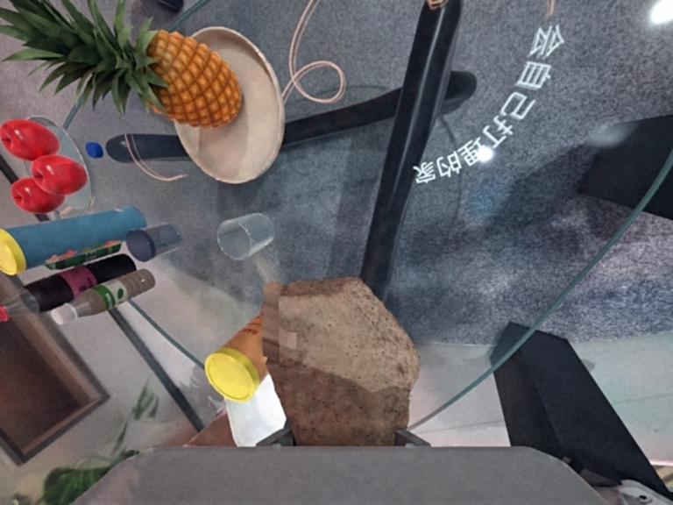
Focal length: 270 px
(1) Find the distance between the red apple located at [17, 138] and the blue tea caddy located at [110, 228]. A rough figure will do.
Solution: approximately 9 in
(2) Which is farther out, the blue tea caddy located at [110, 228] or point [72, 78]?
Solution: the blue tea caddy located at [110, 228]
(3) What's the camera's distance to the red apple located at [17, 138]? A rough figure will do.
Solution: approximately 20 in
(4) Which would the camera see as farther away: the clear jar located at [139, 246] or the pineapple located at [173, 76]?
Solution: the clear jar
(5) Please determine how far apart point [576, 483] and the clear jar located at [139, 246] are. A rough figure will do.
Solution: approximately 23 in
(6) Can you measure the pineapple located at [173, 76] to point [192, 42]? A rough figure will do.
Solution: approximately 2 in
